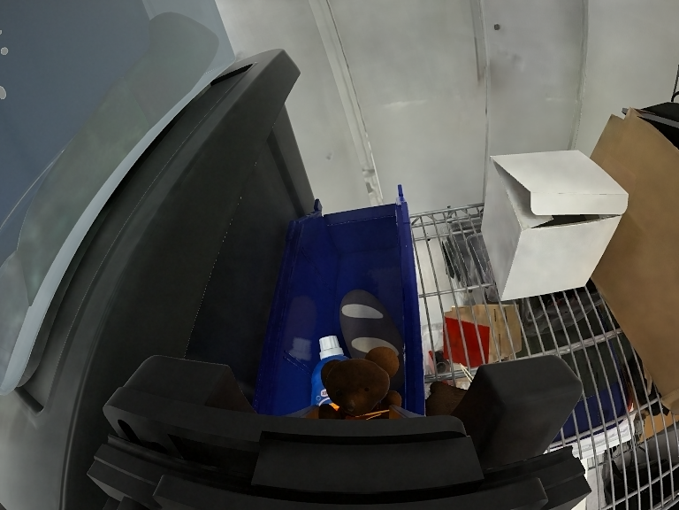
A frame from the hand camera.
What's the distance from my viewpoint to the surface at (408, 167) in m? No need to be exact. 1.06 metres
Would the white cardboard box seen at (526, 202) be more than 0.36 metres from the camera in this shot? nope
is the surface at (269, 112) closer than 0.4 metres to the camera yep
What's the camera depth reading for the brown toy seen at (364, 386) in m? No need to be exact. 0.14 metres
what is distance between the brown toy seen at (364, 386) and the white cardboard box seen at (526, 202)
(in m) No need to be exact. 0.25 metres
How far off is the surface at (614, 307) from whoever took this picture in m? No need to be exact. 0.27 metres
the depth at the surface at (641, 145) in m? No need to be exact. 0.21 metres
